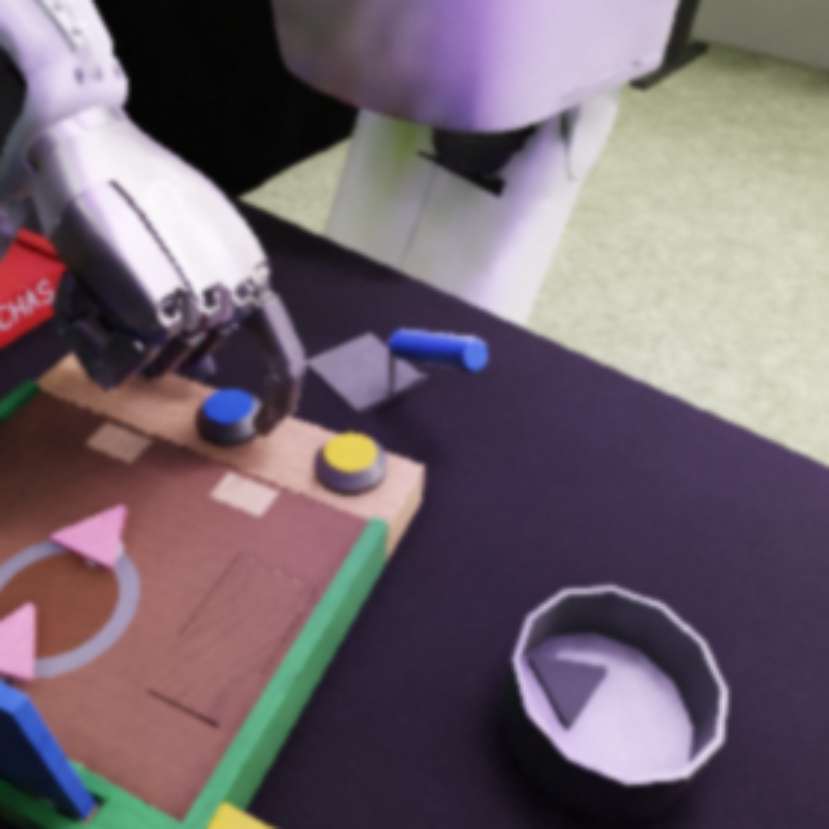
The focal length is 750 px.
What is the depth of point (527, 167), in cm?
69.9
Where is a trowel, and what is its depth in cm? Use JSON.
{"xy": [361, 369], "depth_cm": 57.0}
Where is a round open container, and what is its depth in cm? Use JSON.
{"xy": [646, 753], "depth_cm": 36.7}
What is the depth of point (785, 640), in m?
0.421
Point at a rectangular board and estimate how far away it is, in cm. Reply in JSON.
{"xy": [227, 649], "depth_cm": 36.7}
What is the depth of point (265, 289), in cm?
39.4
